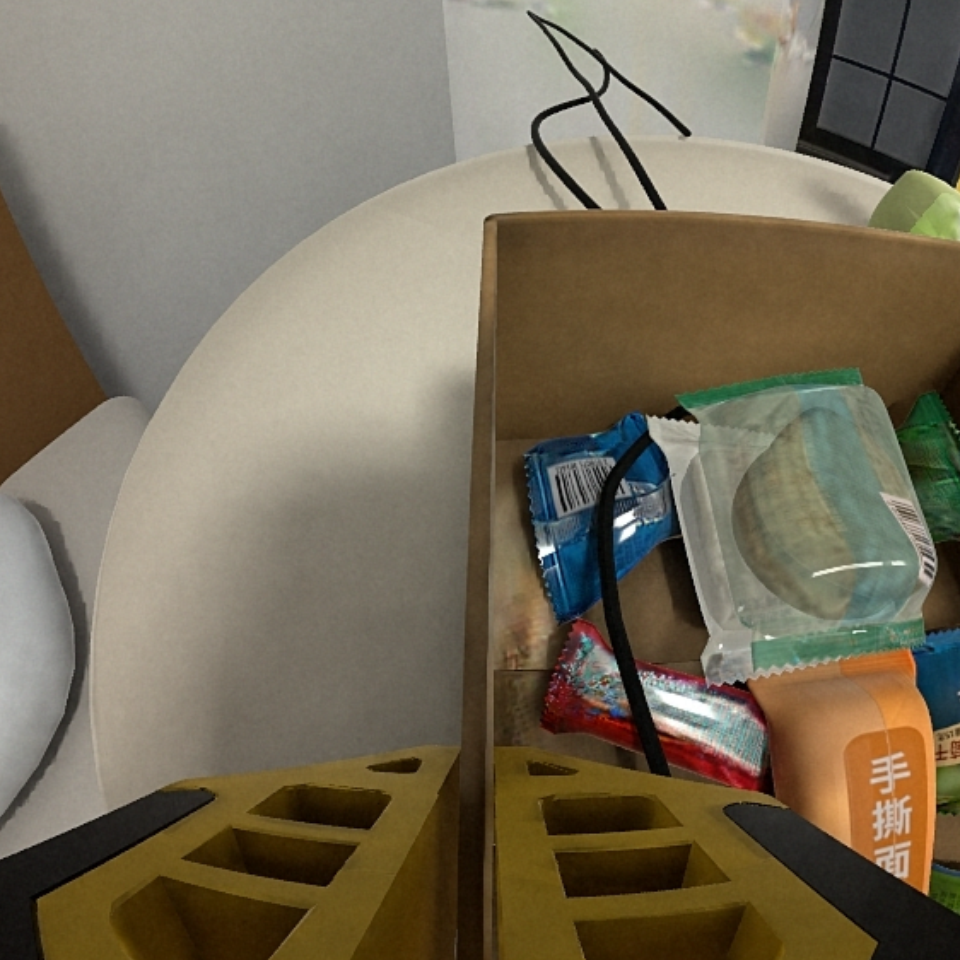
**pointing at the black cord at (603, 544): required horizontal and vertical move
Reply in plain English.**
Shift 1.0 in right and 0.5 in up.

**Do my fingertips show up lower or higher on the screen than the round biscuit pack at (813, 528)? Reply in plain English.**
The fingertips are lower in the image.

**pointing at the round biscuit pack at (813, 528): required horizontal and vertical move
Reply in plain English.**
Shift 2.6 in right and 0.9 in up.

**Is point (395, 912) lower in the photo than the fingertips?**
Yes.

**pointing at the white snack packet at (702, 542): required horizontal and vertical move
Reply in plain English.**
Shift 1.9 in right and 0.5 in up.

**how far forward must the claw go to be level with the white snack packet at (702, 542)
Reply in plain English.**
I'd say 2.6 in.

